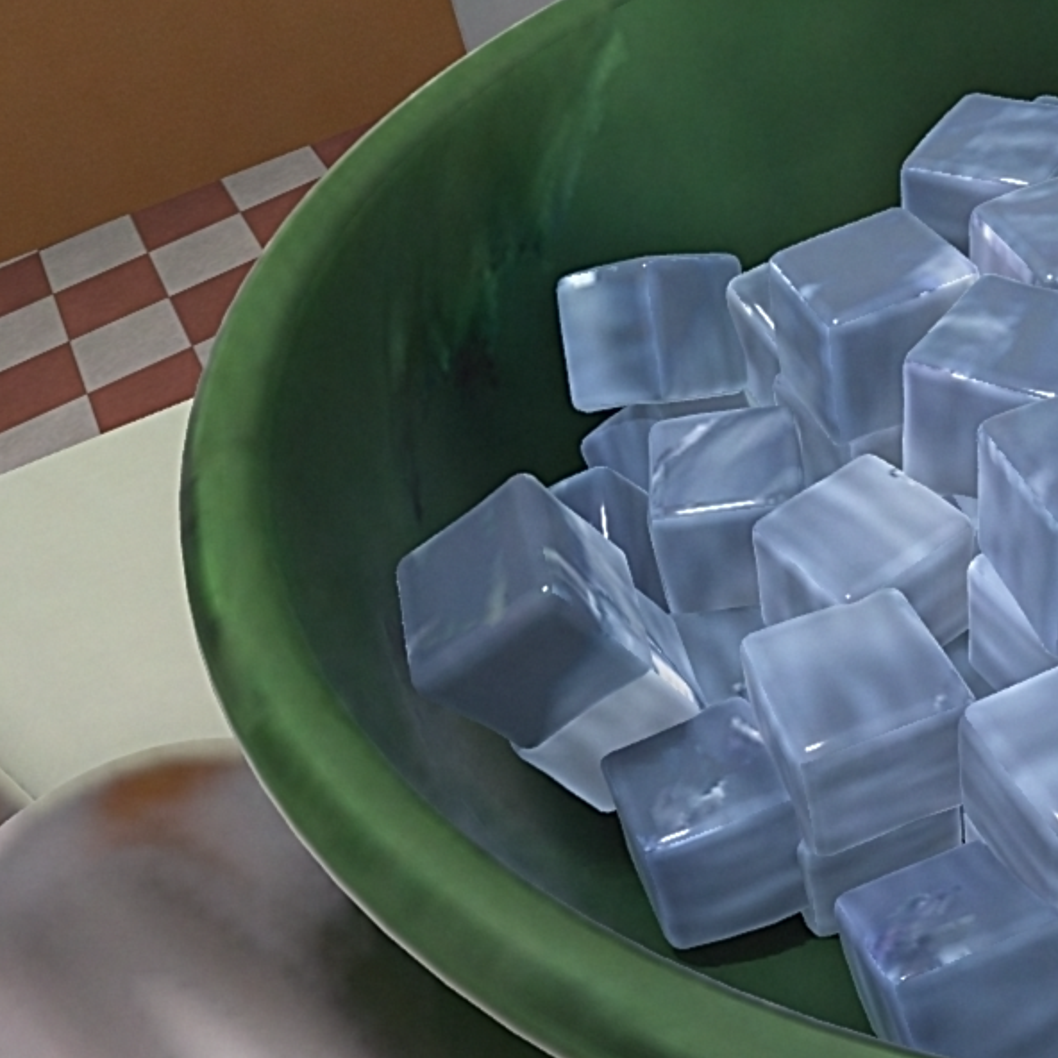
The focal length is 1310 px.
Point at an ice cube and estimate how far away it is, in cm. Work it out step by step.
Pixel: (542, 578)
Edge pixels: (449, 525), (585, 711)
Apparent size = sqrt((585 - 449)**2 + (711 - 525)**2) = 230 px
Real size ~ 2.3 cm
Distance from the camera = focal length * real size / apparent size = 1310 * 2.3 / 230 = 13.1 cm
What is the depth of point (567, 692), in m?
0.13
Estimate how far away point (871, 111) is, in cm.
18.6
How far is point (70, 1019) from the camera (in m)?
0.12
